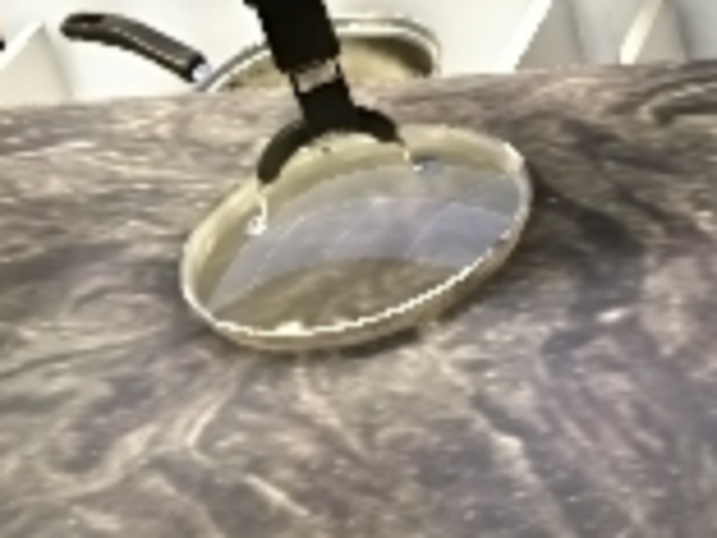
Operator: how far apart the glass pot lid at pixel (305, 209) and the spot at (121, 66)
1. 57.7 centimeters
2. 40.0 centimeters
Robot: 1.
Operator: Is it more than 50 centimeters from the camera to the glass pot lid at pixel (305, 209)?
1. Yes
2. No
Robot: 1.
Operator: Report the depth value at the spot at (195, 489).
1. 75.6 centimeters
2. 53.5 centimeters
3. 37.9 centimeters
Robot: 1.
